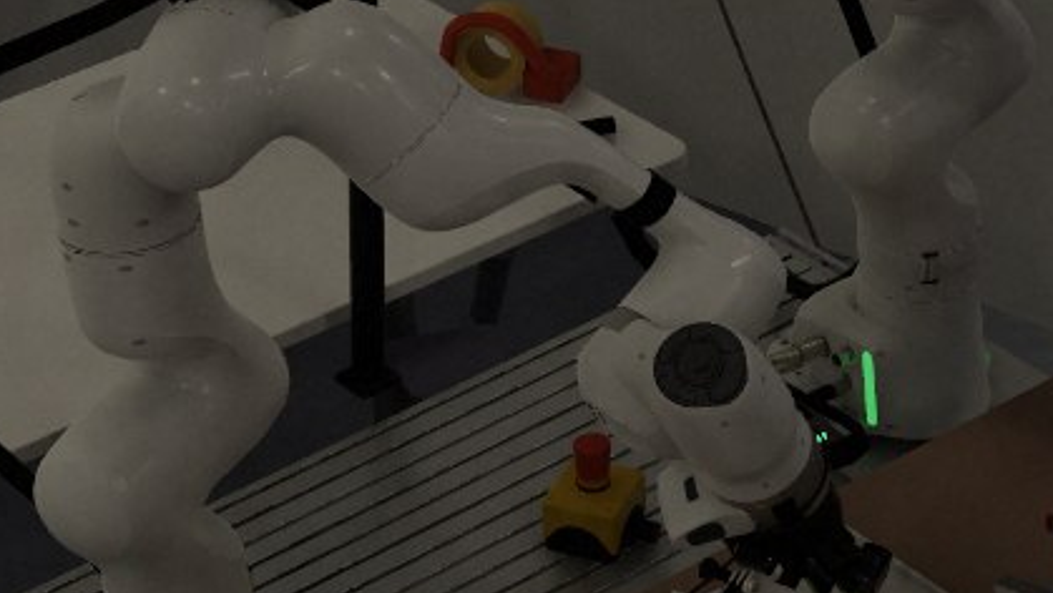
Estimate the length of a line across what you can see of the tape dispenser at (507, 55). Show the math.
True span: about 14.1 cm
Endpoints: (458, 15), (563, 100)
Span in pixels = sqrt((563 - 458)^2 + (100 - 15)^2) = 135 px
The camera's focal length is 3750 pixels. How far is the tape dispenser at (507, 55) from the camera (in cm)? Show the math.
Depth = focal length * true span / span in pixels = 3750 * 14.1 / 135 = 391.7 cm
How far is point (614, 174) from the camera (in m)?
2.767
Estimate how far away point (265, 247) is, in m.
3.727
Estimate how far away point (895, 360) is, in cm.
345.4
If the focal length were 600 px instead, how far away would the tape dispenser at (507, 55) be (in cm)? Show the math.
Depth = focal length * true span / span in pixels = 600 * 14.1 / 135 = 62.7 cm
